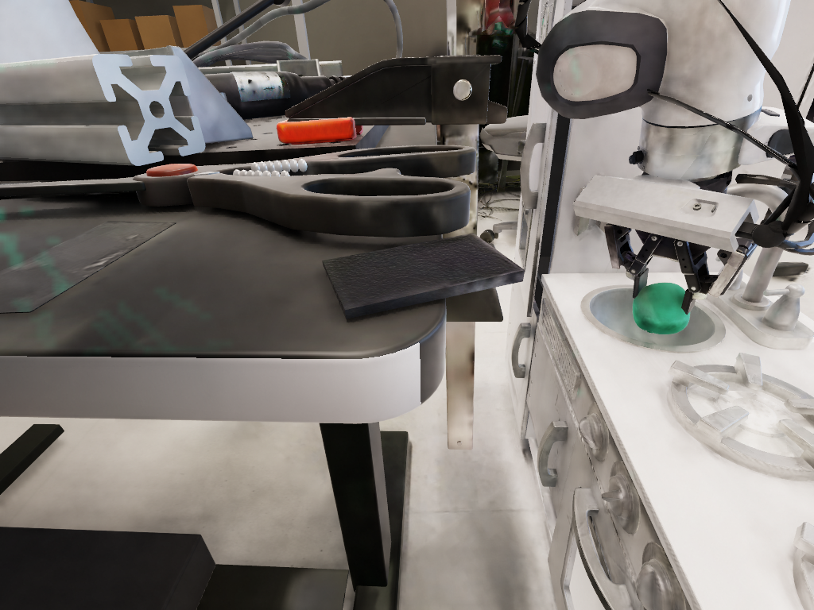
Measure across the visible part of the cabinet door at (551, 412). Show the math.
Actual span ≈ 25.7 cm
Endpoints: (537, 323), (564, 487)
Span in the image = √((564 - 537)² + (487 - 323)²) = 166 px
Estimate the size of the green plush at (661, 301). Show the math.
Actual span ≈ 6.4 cm
Endpoints: (661, 282), (661, 334)
Span in the image = 334 - 282 = 52 px
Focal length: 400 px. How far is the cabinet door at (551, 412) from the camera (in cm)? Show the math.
Depth = focal length × actual span / span in the image = 400 × 25.7 / 166 = 61.9 cm
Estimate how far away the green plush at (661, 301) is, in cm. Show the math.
Depth = focal length × actual span / span in the image = 400 × 6.4 / 52 = 49.2 cm
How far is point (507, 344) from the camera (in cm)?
101.5
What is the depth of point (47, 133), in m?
0.17
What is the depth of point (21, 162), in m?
0.19
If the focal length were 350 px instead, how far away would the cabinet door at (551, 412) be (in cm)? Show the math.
Depth = focal length × actual span / span in the image = 350 × 25.7 / 166 = 54.2 cm
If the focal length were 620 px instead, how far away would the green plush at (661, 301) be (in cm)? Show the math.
Depth = focal length × actual span / span in the image = 620 × 6.4 / 52 = 76.3 cm
